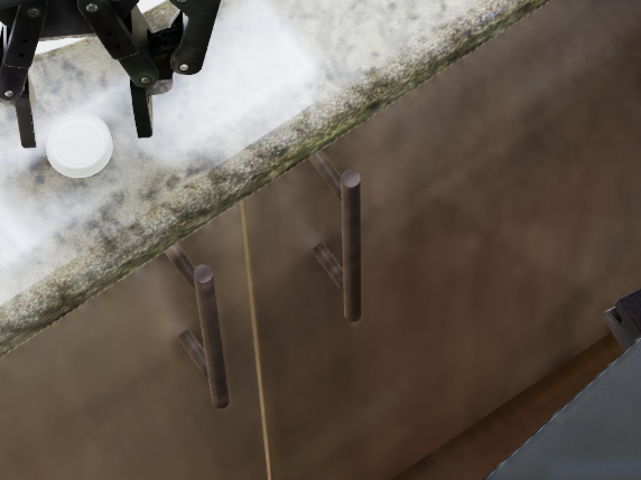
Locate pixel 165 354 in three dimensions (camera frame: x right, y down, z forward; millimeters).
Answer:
(-84, 62, 1776)

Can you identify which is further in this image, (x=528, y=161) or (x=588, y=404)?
(x=528, y=161)

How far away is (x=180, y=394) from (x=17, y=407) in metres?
0.167

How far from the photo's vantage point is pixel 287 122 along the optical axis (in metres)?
1.525

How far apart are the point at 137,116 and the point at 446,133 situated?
0.324 m

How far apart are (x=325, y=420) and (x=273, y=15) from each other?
1.875 ft

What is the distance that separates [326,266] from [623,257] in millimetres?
456

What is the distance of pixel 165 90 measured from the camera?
1464 mm

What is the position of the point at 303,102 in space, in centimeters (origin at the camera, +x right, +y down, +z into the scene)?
(-0.8, -6.4, 152.8)

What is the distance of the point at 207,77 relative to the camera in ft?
5.031

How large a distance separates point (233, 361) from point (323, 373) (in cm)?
13.5

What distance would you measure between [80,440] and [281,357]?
15.5 cm

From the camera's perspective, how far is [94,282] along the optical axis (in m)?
1.508

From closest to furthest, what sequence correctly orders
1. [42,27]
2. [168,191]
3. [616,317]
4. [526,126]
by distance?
[42,27] < [168,191] < [616,317] < [526,126]

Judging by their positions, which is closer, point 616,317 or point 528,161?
point 616,317

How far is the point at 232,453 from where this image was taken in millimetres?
2007

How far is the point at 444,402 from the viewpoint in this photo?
2211mm

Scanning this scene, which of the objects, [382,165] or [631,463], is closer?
[631,463]

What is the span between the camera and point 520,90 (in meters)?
1.775

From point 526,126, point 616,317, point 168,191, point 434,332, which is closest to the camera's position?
point 168,191

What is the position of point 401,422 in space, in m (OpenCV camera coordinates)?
(0.054, 0.122, 2.187)

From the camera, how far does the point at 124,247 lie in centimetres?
150.6

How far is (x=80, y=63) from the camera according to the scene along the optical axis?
1537mm
